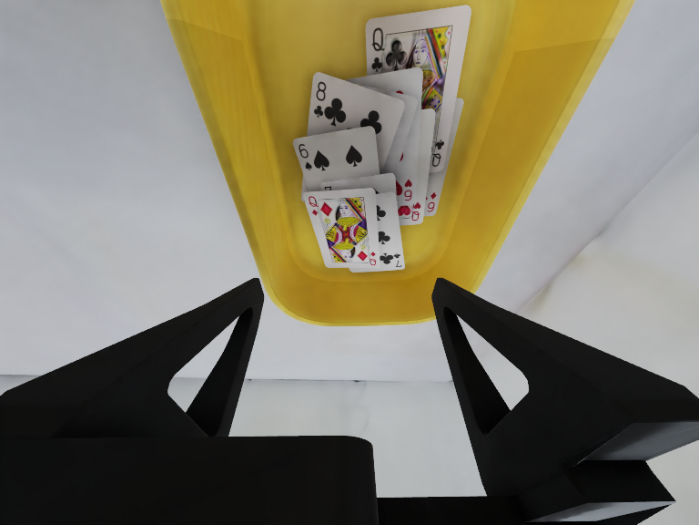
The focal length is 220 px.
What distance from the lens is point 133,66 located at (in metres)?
0.131

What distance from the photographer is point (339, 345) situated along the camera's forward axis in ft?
1.121

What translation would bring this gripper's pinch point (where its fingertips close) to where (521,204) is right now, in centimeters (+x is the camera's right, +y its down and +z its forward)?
(9.5, -4.5, 0.7)

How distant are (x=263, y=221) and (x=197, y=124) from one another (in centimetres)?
8.2

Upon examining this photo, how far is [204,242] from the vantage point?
21.3 cm

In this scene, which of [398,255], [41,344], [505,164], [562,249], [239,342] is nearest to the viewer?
[239,342]

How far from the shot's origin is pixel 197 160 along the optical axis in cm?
16.6

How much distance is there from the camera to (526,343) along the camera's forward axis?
60mm

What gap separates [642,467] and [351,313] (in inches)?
6.43

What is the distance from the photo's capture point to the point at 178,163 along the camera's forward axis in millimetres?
166

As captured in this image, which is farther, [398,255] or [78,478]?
[398,255]

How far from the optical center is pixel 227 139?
103 millimetres

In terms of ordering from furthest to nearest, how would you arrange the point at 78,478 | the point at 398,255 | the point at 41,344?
the point at 41,344
the point at 398,255
the point at 78,478

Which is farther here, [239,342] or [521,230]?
[521,230]

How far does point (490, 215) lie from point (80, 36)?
256 mm

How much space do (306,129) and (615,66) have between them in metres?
0.194

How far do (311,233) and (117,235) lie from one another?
0.582 feet

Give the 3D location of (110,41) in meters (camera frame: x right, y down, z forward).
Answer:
(-0.132, -0.122, 0.124)

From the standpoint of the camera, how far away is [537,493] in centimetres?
5.7

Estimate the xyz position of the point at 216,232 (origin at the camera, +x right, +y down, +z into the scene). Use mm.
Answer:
(-122, -27, 206)

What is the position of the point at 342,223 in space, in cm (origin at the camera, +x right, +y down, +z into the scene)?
(-0.6, -3.2, 18.3)

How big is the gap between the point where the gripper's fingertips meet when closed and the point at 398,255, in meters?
0.100

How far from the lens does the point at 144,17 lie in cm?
11.9

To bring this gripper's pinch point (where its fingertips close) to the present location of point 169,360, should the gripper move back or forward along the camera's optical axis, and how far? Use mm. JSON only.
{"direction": "back", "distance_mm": 59}

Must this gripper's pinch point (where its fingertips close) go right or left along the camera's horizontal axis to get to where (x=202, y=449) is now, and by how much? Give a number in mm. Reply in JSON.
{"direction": "left", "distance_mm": 23}

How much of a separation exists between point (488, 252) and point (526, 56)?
10.2 cm

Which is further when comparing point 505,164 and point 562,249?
point 562,249
